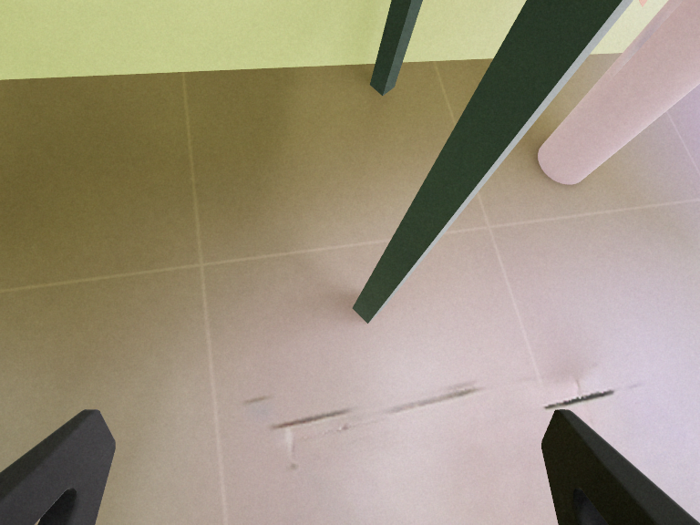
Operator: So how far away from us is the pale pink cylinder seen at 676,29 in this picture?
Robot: 68.5 cm
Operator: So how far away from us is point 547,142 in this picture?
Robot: 102.5 cm
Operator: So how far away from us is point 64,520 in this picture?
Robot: 8.8 cm
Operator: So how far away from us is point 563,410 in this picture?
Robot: 9.6 cm
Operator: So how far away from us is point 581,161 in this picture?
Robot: 95.9 cm
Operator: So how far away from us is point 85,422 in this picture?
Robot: 9.2 cm
